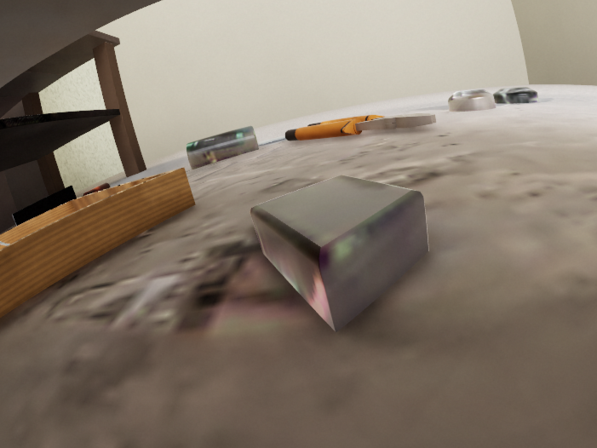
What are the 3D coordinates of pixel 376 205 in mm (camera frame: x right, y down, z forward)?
(17, -4, 66)

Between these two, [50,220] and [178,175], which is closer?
[178,175]

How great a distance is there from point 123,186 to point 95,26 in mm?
221

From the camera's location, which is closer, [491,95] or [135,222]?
[135,222]

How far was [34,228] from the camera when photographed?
25.1 centimetres

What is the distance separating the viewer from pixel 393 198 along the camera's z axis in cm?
6.7

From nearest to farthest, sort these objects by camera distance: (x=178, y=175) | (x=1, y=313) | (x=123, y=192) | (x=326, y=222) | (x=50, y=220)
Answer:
1. (x=326, y=222)
2. (x=1, y=313)
3. (x=123, y=192)
4. (x=178, y=175)
5. (x=50, y=220)

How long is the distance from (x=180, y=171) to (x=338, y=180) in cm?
12.2

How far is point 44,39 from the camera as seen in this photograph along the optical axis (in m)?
0.02

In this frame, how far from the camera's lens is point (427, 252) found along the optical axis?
74 mm

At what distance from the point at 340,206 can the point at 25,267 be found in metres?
0.14

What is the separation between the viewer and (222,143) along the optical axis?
0.42 metres

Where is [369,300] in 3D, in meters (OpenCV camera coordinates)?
(0.014, 0.016, 0.061)

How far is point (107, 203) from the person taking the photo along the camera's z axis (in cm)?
13.7

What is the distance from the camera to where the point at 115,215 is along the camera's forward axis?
0.463 ft

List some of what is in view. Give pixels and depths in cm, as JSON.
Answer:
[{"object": "translucent cylinder", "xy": [237, 142], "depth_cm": 42.1}, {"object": "wooden tray", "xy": [171, 194], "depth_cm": 17.3}, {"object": "orange handled pliers", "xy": [353, 123], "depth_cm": 31.3}, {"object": "small grey block", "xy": [357, 221], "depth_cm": 6.0}]

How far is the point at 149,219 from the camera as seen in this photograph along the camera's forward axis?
16.0cm
